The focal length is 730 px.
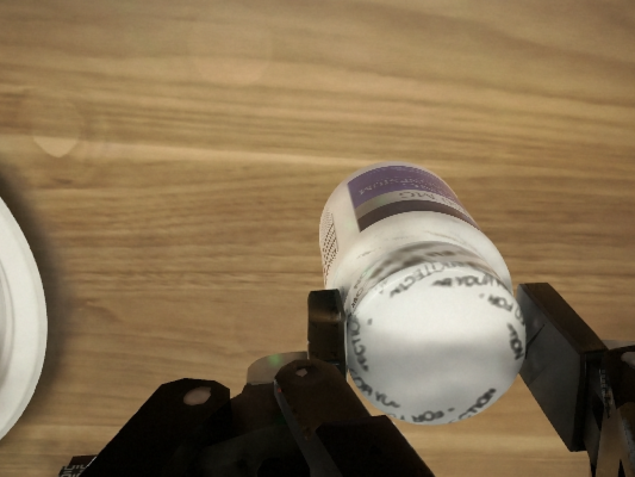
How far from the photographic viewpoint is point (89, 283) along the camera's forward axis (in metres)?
0.37

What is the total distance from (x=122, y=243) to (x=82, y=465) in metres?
0.13

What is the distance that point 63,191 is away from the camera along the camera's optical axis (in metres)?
0.35

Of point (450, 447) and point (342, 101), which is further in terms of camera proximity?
point (450, 447)

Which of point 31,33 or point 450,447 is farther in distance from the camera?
point 450,447

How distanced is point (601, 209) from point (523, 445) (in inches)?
5.63

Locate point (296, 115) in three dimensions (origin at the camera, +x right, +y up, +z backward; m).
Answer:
(-0.010, 0.058, -0.344)

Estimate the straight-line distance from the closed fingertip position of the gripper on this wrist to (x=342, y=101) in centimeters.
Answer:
18.9

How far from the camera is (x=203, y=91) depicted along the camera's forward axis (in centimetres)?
33.9

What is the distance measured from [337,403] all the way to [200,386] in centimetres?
2.4

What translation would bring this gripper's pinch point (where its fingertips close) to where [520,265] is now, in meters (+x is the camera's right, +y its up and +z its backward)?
(0.079, 0.005, -0.200)

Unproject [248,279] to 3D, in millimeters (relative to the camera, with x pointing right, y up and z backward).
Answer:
(-35, -21, -373)

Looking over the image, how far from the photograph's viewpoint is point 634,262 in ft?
1.23

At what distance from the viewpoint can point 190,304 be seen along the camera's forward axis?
0.38m

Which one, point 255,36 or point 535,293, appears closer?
point 535,293

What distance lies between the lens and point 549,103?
34.4 cm

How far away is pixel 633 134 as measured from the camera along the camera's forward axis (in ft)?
1.15

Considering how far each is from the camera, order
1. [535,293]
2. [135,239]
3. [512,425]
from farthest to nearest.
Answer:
1. [512,425]
2. [135,239]
3. [535,293]

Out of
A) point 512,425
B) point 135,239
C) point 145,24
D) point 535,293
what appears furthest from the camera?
point 512,425

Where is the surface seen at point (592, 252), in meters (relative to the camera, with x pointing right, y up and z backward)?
(0.141, -0.007, -0.372)

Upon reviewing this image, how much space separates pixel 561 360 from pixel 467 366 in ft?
0.08

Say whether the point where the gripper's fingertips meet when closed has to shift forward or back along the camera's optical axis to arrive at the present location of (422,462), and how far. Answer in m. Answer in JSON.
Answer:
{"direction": "back", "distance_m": 0.078}

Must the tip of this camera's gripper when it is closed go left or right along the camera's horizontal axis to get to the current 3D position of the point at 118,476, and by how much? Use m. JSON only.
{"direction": "left", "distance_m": 0.052}

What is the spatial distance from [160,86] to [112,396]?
0.559 ft

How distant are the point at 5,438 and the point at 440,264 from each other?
1.103 ft

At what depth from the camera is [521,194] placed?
14.18 inches

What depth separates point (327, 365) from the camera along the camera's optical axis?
0.13 meters
